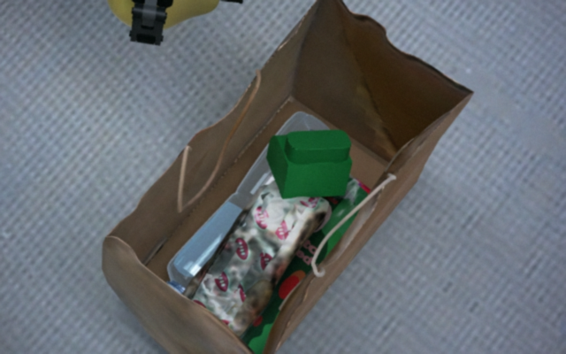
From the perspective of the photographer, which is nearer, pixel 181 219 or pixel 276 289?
pixel 276 289

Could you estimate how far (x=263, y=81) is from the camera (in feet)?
3.772

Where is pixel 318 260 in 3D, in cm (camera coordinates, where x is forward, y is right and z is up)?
(119.8, 3.4, -7.9)

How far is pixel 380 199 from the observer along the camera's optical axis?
110.5 centimetres

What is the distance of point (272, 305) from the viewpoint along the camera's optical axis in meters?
1.180

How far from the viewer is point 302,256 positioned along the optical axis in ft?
3.916

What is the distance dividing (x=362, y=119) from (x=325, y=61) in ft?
0.266

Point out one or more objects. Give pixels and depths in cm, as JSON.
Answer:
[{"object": "snack pack", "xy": [267, 219], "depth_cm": 117.5}, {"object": "green block", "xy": [298, 167], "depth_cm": 115.3}]

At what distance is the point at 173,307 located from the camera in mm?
1012

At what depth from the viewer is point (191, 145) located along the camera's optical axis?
3.422 ft

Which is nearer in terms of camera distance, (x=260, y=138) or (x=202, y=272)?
(x=202, y=272)

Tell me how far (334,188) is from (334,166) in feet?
0.090

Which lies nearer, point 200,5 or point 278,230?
point 200,5

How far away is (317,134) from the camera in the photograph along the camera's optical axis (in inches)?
45.81

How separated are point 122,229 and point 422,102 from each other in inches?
11.28

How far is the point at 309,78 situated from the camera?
1243 millimetres

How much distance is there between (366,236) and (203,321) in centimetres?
27.2

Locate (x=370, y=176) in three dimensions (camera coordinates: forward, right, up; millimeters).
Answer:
(1288, 89, 0)
